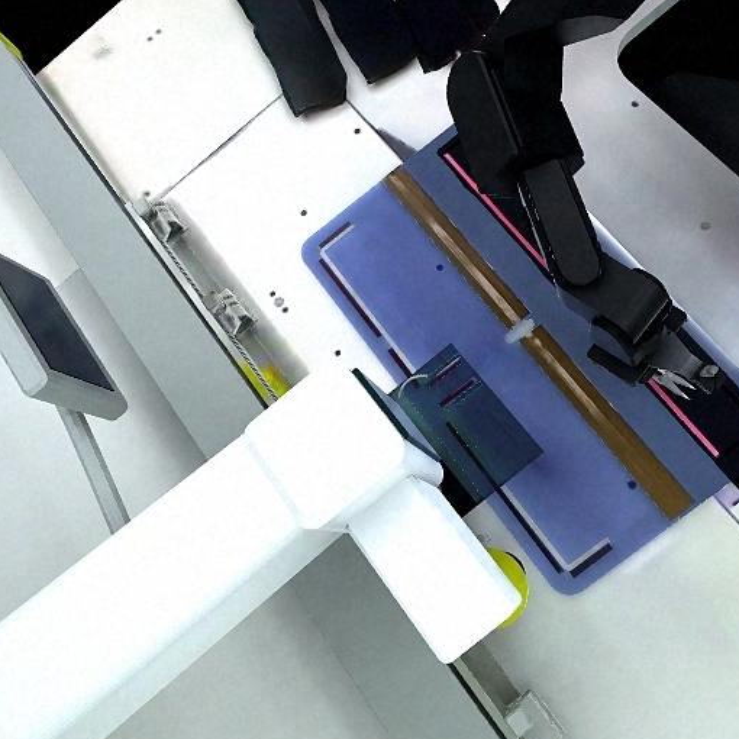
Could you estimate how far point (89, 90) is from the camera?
1.369m

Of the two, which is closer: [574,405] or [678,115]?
[574,405]

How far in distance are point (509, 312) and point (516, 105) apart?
31.2 cm

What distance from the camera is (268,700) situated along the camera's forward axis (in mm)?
1074

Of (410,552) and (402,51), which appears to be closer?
(410,552)

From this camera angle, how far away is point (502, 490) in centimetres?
106.0

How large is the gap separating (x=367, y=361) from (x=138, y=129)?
581 millimetres

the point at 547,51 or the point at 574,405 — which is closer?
the point at 547,51

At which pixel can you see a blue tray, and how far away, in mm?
(541, 429), 1066 mm

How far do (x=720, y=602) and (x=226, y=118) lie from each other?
0.997 metres

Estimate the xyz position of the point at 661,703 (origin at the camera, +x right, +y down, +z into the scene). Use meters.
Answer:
(0.343, 0.393, 0.969)

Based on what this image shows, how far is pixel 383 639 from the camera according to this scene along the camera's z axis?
98.3cm

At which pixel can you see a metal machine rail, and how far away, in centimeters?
(229, 370), 110.7 centimeters

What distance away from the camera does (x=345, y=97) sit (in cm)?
124.4

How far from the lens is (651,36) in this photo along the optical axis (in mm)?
2021

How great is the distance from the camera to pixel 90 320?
4.154 ft

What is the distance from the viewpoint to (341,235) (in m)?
1.196

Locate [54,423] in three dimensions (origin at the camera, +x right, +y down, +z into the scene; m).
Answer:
(-0.494, 0.085, 1.241)

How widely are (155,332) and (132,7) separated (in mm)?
644
